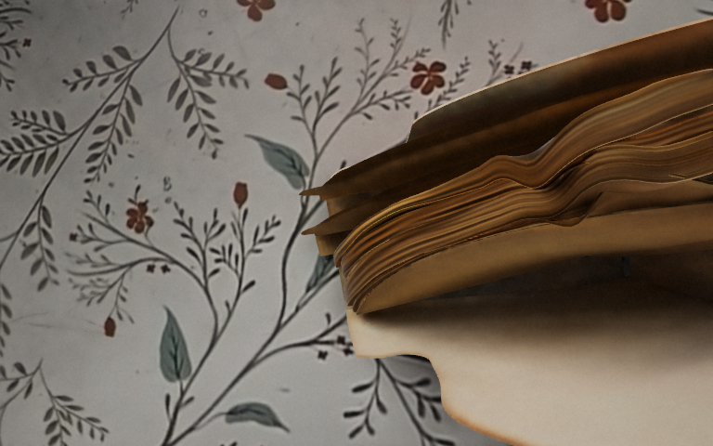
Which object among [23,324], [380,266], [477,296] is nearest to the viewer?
[380,266]

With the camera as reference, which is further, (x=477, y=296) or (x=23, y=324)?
(x=23, y=324)

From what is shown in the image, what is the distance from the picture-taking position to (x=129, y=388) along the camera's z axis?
0.176 m

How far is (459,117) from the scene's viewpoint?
0.084 metres

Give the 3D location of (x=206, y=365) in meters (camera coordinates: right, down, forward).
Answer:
(-0.065, 0.062, 0.172)

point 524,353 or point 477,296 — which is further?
point 477,296

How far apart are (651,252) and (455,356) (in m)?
0.067

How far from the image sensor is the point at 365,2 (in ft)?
0.545

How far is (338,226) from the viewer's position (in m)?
0.137

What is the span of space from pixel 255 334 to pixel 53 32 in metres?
0.166

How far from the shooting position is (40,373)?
181 millimetres

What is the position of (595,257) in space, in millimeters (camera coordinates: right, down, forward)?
(92, 13, 153)

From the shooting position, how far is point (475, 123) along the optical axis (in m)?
0.076

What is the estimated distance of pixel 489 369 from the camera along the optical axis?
0.100 m

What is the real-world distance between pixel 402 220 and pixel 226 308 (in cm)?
10.9

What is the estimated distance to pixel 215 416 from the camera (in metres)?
0.171

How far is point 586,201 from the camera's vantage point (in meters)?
0.065

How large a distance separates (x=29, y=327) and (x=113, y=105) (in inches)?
4.28

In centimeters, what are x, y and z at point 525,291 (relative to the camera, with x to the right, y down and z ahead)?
(6.6, 2.7, 15.5)

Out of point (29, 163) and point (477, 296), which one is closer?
point (477, 296)

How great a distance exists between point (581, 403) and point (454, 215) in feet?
0.150

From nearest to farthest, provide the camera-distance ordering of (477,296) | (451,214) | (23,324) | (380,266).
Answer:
(451,214)
(380,266)
(477,296)
(23,324)

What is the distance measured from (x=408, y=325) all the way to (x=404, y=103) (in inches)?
3.51
